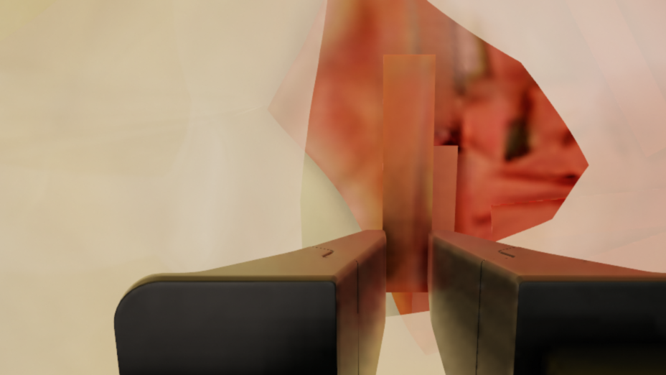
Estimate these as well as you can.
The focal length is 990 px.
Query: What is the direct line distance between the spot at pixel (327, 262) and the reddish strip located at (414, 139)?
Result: 5.5 cm
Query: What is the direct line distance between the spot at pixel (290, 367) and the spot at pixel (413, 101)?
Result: 7.3 cm
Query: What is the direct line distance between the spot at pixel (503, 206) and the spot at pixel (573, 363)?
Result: 11.8 cm
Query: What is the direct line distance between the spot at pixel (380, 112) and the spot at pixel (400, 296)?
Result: 4.8 cm
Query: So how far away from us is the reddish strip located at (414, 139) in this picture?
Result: 19.0 cm
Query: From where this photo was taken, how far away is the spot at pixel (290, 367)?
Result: 13.1 cm
